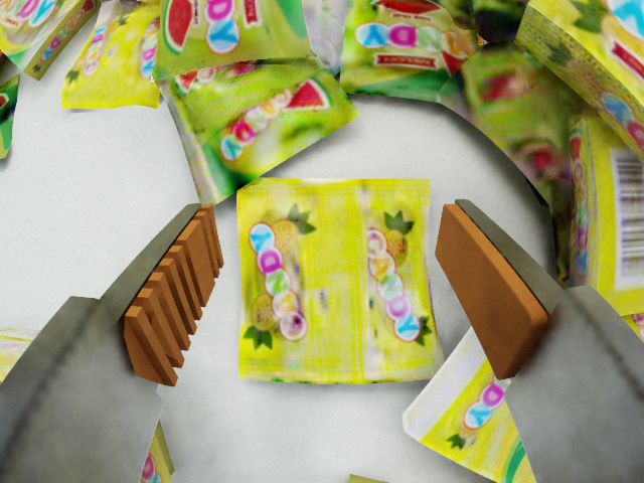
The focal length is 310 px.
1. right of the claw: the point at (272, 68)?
no
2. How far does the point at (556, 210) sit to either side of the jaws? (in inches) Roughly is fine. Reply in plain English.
3in right, roughly.
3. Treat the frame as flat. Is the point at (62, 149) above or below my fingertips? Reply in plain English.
In the frame, the point at (62, 149) is above the fingertips.
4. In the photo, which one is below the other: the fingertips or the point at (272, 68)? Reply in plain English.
In the photo, the fingertips are below the point at (272, 68).
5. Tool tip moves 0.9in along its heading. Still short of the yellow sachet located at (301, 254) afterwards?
no
